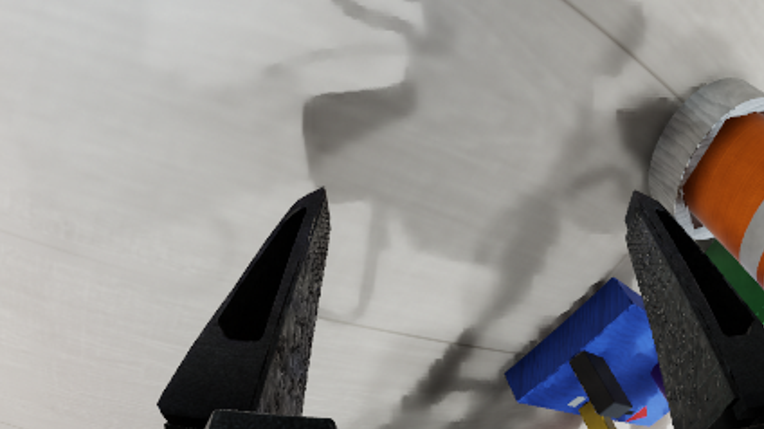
Looking down the gripper's axis, the fingertips are behind the blue rectangular board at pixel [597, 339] by 7.4 cm.
The TCP must translate sideways to align with the blue rectangular board, by 9.1 cm right.
